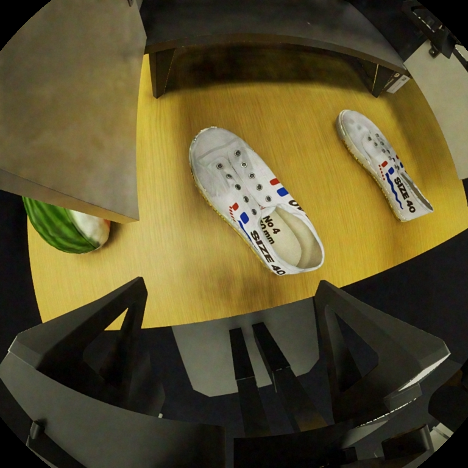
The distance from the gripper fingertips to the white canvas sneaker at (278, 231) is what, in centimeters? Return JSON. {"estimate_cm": 18.6}
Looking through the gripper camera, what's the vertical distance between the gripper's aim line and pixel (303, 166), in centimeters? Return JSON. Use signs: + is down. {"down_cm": -2.3}
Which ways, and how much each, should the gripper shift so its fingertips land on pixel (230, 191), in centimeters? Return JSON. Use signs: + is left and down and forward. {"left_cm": 0.3, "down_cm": -0.3, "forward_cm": 16.5}
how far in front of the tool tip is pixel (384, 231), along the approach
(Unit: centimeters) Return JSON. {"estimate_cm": 19.8}
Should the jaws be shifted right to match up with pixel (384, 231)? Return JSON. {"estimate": true}
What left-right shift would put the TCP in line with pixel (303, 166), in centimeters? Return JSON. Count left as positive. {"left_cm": -11.8}
